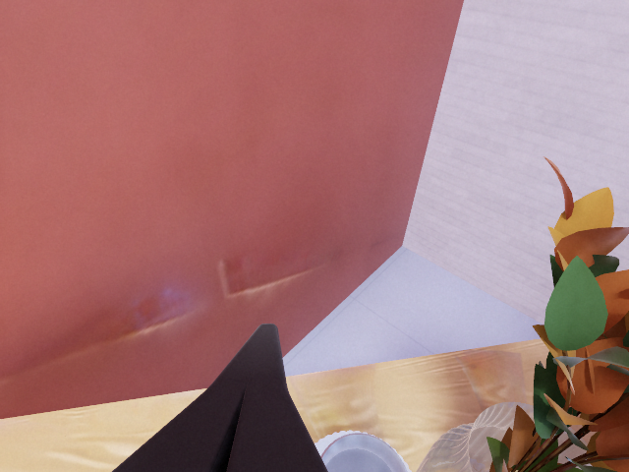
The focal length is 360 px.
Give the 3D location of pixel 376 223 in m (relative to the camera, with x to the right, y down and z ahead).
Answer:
(0.243, -0.048, 1.398)

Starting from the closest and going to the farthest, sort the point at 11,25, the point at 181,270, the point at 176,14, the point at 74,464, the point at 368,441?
the point at 368,441, the point at 11,25, the point at 74,464, the point at 176,14, the point at 181,270

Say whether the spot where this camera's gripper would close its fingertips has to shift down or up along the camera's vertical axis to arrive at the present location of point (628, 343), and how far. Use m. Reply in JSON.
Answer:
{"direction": "down", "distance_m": 0.024}

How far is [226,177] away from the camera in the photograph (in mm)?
707

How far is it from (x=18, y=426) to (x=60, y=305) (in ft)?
0.58

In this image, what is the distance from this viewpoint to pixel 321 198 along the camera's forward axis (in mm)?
1008

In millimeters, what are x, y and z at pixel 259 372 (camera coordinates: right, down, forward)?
(-11, 28, 74)

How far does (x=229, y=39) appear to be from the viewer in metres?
0.57

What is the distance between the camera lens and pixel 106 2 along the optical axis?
1.419ft

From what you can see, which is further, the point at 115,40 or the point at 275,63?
the point at 275,63

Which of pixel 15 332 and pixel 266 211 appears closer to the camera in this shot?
pixel 15 332

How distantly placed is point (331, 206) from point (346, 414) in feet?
2.23

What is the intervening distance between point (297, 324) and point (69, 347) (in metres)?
0.77

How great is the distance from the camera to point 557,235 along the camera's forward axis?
0.21 metres

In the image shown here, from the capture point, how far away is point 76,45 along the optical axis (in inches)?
16.94

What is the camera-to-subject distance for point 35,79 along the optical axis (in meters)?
0.42

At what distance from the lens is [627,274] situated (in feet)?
0.66

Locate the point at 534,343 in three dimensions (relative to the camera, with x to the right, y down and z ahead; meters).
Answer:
(0.339, 0.166, 0.555)

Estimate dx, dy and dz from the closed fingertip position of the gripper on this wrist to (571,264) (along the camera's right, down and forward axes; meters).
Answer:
(0.134, -0.017, 0.064)

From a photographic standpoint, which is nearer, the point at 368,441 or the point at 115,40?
the point at 368,441

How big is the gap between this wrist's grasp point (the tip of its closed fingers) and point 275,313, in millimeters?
1046

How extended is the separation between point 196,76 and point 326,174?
47.0cm

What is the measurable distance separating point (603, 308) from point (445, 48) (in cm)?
119.3

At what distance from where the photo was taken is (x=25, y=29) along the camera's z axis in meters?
0.39

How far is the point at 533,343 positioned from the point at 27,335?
0.78 metres

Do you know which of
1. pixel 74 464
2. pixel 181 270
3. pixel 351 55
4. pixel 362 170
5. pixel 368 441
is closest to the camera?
pixel 368 441

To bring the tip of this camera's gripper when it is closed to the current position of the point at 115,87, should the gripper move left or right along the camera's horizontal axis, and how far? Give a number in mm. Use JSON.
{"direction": "left", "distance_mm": 254}
